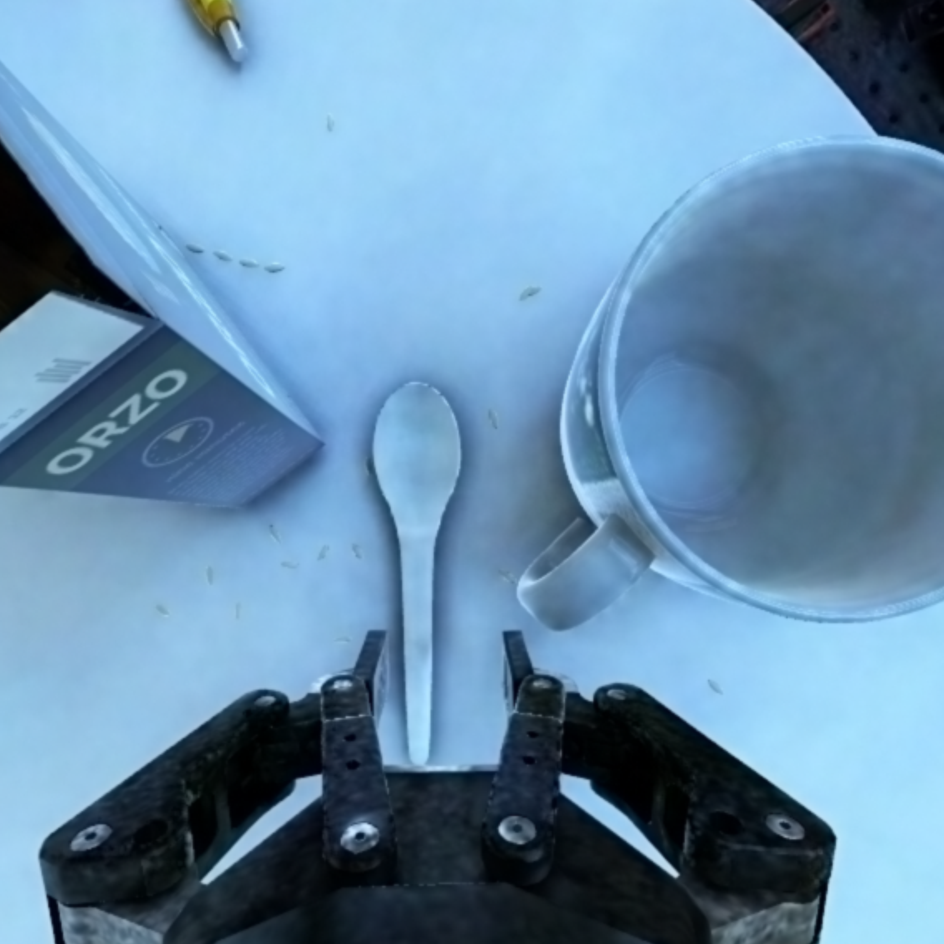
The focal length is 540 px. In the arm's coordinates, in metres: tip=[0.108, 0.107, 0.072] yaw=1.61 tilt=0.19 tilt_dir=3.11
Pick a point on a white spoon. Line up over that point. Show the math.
White spoon: at (419, 489)
Where the gripper would land: (446, 640)
Error right in the image ≈ -0.011 m
Error up in the image ≈ 0.061 m
Image right, in the arm's axes = (cos(yaw), sin(yaw)) = (cos(1.61), sin(1.61)) = (-0.039, 0.999)
Image up, in the arm's axes = (-sin(yaw), cos(yaw)) = (-0.999, -0.039)
Move = error right × image right + error up × image up = -0.011 × (-0.039, 0.999) + 0.061 × (-0.999, -0.039) = (-0.061, -0.013) m
Goal = tip + move = (0.108, 0.107) + (-0.061, -0.013) = (0.047, 0.094) m
Distance to move = √((-0.061)² + (-0.013)²) = 0.062 m
Already lined up (within 0.02 m)? 0.062 ≥ 0.02, so no
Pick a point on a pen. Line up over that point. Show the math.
Pen: at (220, 17)
Where the gripper would land: (446, 640)
Error right in the image ≈ -0.086 m
Error up in the image ≈ 0.243 m
Image right, in the arm's axes = (cos(yaw), sin(yaw)) = (cos(1.61), sin(1.61)) = (-0.039, 0.999)
Image up, in the arm's axes = (-sin(yaw), cos(yaw)) = (-0.999, -0.039)
Move = error right × image right + error up × image up = -0.086 × (-0.039, 0.999) + 0.243 × (-0.999, -0.039) = (-0.239, -0.095) m
Goal = tip + move = (0.108, 0.107) + (-0.239, -0.095) = (-0.131, 0.012) m
Distance to move = √((-0.239)² + (-0.095)²) = 0.257 m
Already lined up (within 0.02 m)? 0.257 ≥ 0.02, so no
